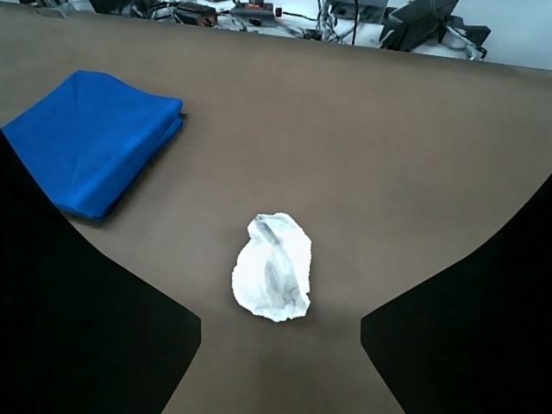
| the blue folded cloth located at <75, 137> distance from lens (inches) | 9 |
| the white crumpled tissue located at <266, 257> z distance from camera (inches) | 6 |
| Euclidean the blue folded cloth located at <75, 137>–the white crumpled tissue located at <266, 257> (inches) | 10 |
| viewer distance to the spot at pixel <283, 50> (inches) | 15 |
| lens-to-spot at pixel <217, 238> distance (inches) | 8 |
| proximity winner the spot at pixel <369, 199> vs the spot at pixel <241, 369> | spot at pixel <241, 369> |
